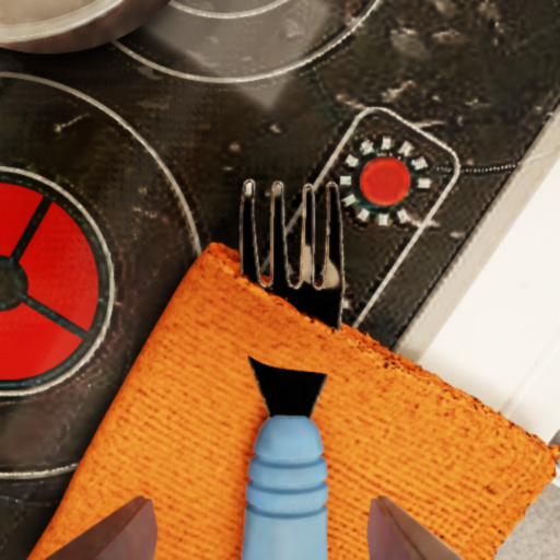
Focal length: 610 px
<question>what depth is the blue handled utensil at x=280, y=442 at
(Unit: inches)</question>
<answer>5.7</answer>
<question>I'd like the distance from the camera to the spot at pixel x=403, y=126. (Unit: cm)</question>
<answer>15.3</answer>
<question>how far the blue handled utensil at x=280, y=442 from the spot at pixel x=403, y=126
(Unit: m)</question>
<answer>0.083</answer>
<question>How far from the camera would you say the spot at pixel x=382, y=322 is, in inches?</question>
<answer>6.3</answer>
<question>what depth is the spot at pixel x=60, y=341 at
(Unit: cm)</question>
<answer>16.4</answer>
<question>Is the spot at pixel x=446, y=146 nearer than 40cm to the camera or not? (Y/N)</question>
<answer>Y</answer>
